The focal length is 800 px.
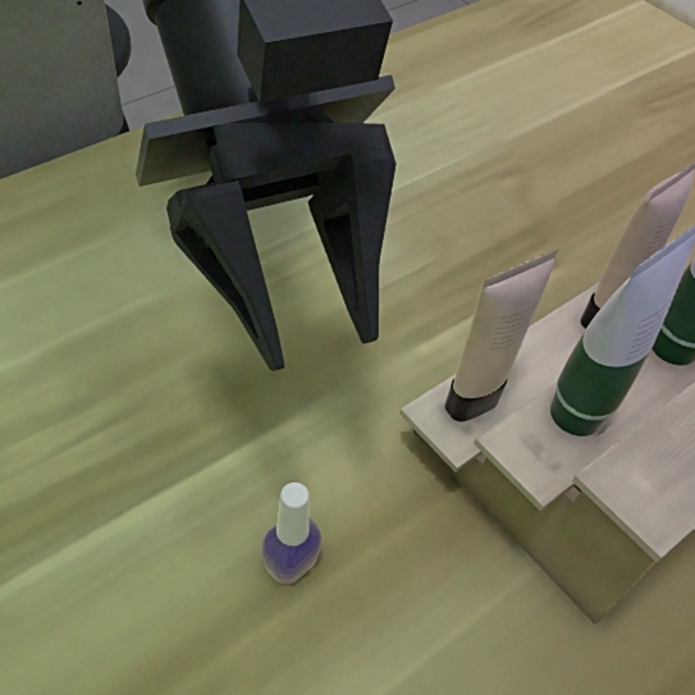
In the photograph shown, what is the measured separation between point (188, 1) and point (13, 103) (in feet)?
1.30

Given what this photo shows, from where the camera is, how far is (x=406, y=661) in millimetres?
423

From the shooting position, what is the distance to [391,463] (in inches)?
19.55

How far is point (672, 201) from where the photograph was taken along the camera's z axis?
0.44 meters

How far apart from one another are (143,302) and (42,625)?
0.23 m

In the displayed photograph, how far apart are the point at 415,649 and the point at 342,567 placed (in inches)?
2.34

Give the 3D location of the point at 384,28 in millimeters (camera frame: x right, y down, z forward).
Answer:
(11, -99, 249)

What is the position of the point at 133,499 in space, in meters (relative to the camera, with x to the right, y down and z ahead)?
(-0.126, 0.090, 0.467)

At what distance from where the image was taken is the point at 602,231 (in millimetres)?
646

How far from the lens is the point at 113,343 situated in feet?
1.76

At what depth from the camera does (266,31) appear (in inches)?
9.32

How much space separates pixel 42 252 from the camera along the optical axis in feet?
1.91

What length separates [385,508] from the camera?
1.566 ft

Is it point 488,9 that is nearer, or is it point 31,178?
point 31,178

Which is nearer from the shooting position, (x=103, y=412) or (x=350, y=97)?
(x=350, y=97)

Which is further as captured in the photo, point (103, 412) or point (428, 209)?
point (428, 209)

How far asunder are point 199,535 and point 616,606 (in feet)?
0.79
